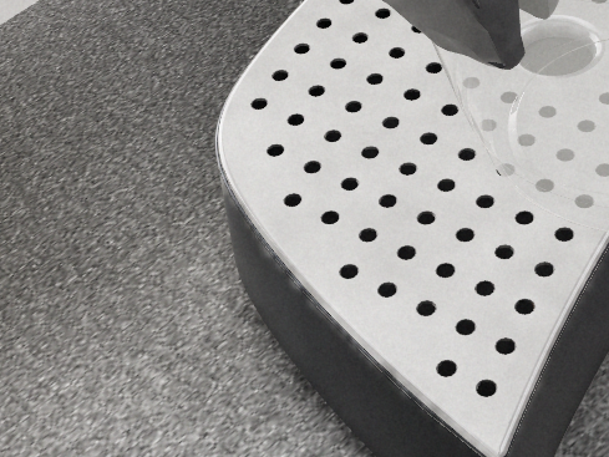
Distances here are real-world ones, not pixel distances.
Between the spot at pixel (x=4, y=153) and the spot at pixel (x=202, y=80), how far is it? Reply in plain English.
I get 0.051 metres.
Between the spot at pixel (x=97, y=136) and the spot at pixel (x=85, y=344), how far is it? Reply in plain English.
I get 0.064 metres.
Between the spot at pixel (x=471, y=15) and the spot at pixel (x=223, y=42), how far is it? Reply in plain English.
I get 0.211 metres.
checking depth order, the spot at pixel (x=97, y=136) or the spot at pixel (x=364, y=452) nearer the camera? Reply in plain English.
Looks like the spot at pixel (x=364, y=452).
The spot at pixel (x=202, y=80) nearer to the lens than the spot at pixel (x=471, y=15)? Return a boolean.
False
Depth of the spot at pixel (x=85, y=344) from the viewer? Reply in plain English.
It's roughly 0.305 metres from the lens.
